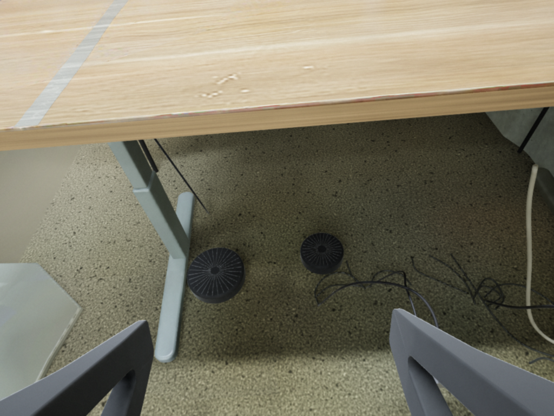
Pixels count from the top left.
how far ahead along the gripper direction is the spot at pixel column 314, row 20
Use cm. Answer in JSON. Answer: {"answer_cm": 37.2}
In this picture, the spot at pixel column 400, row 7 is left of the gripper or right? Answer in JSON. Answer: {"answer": "right"}
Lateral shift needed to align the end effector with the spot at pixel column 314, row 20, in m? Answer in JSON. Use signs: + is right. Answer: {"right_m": 0.058}
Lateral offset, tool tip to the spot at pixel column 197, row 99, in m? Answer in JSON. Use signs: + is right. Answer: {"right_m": -0.065}
